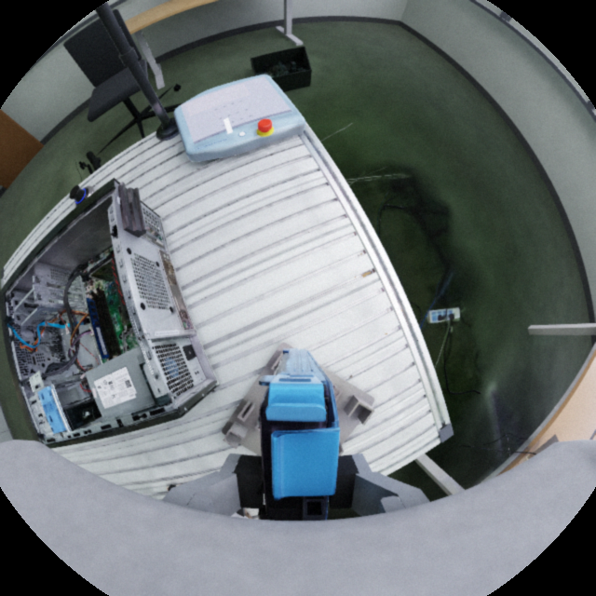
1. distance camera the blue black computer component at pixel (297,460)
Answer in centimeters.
6.3 centimeters
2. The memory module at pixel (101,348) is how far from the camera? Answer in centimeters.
37.4 centimeters
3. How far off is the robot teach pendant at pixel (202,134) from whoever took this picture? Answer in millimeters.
414 millimeters
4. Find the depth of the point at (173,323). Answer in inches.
13.4 inches
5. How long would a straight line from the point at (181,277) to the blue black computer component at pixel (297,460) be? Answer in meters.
0.442 meters
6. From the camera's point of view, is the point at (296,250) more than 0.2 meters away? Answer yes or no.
yes
